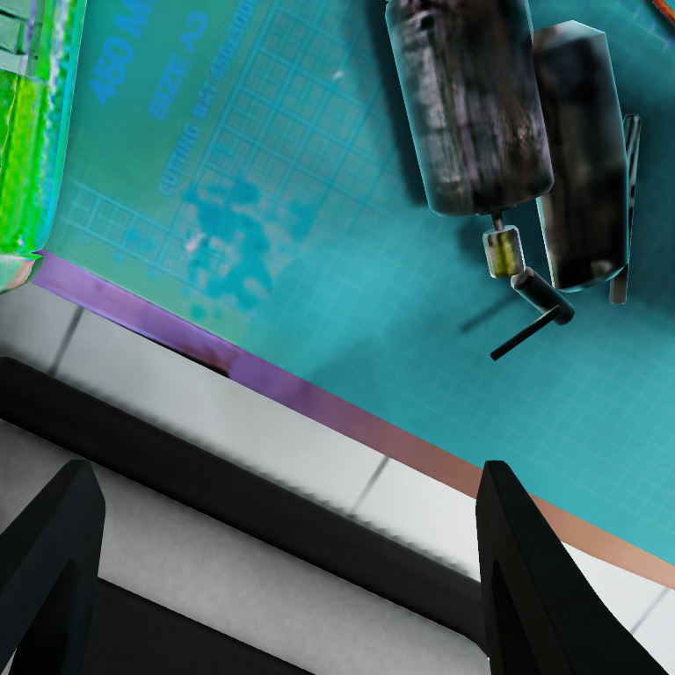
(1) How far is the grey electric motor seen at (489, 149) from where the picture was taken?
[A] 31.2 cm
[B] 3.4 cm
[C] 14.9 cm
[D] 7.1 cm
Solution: [C]
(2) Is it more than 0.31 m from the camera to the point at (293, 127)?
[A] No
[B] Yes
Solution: [A]
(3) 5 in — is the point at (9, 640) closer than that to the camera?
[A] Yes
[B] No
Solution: [A]
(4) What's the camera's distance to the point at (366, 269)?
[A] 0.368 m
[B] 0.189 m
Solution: [B]
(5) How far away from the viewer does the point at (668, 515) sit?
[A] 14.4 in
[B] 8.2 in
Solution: [B]
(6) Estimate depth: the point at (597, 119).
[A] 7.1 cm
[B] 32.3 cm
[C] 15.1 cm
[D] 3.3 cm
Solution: [C]
